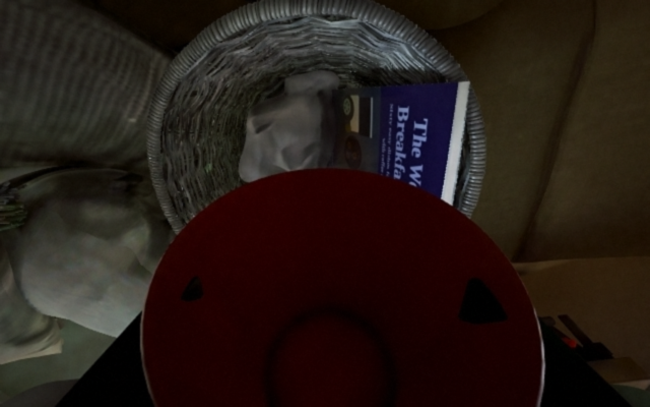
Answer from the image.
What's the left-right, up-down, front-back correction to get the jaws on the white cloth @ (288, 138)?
left 4.8 cm, up 2.1 cm, forward 24.3 cm
